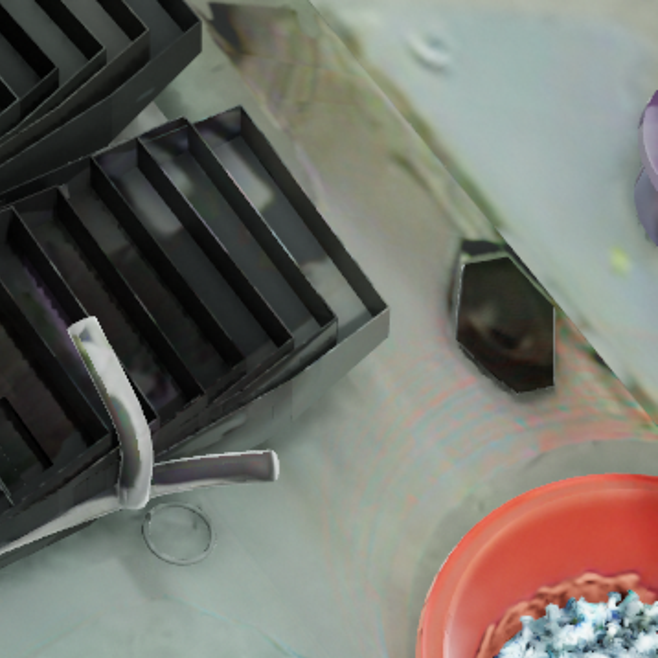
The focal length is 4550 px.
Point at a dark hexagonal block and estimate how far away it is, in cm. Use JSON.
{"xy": [491, 304], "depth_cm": 226.8}
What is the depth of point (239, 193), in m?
2.19
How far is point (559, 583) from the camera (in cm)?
216.9
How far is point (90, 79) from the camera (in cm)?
220.1
